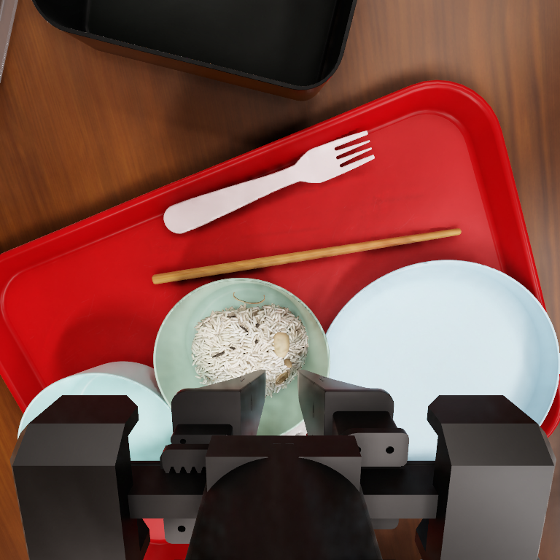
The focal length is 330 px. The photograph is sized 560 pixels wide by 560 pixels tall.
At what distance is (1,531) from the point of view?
1.029ft

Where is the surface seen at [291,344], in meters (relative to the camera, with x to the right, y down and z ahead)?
(0.009, 0.051, 0.264)

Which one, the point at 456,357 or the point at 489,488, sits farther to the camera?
the point at 456,357

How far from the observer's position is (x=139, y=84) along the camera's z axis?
9.45 inches

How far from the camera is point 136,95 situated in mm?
241

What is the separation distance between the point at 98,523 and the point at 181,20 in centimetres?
28.4

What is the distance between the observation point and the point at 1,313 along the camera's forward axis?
266 mm

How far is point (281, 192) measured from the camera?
0.824 ft

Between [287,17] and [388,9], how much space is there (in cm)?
7.0

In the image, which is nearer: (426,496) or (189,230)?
(426,496)

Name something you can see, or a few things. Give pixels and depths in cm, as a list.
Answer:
- brown wooden chopstick (216, 270): 25.5 cm
- light green bowl (171, 349): 24.4 cm
- white plastic fork (222, 203): 24.5 cm

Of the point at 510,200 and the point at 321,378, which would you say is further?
the point at 510,200

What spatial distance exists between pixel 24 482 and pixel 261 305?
17.6cm

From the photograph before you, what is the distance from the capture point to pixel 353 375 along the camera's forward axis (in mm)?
275

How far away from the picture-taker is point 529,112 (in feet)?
0.799

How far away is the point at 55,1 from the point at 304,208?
0.659 ft

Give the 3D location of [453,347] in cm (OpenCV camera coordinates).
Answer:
(14.0, 5.4, 27.0)

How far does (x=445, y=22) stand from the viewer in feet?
0.762
